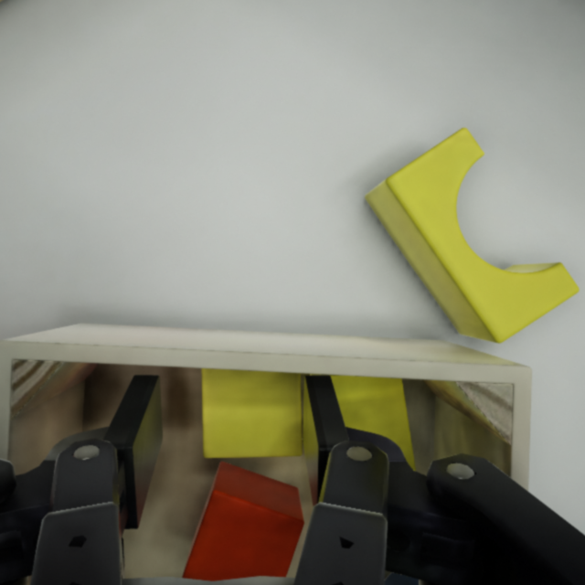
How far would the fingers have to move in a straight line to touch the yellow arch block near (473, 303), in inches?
3.1
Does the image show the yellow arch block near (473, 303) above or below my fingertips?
above
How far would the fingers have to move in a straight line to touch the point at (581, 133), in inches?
6.1
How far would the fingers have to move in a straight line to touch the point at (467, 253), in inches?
3.3
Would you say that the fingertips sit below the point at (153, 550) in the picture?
no
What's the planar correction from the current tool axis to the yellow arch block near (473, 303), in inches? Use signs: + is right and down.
2.8, -1.1
